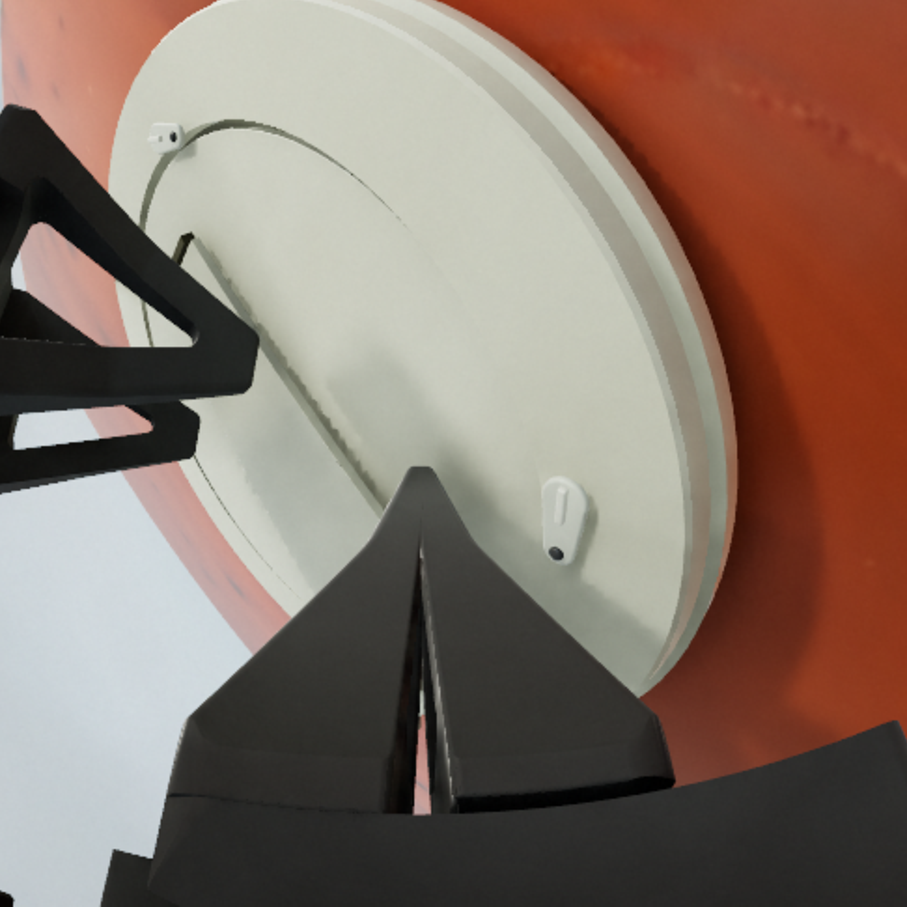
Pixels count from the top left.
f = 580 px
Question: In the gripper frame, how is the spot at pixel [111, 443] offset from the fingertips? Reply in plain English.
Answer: Using the gripper's own axes, the move from the fingertips to the spot at pixel [111, 443] is 3.7 inches left, 0.8 inches down and 1.5 inches forward.

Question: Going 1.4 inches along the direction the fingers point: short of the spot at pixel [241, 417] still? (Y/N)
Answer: Y

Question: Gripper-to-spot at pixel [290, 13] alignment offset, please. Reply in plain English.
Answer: To aim the arm at the spot at pixel [290, 13], jog it 1.0 inches left and 3.5 inches up.

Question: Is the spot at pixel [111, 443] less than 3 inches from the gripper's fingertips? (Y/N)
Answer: N

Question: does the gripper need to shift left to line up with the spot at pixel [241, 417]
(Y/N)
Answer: Y

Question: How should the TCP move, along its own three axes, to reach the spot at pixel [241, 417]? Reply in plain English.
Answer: The hand-frame displacement from the fingertips to the spot at pixel [241, 417] is 2.1 inches left, 0.7 inches down and 1.9 inches forward.

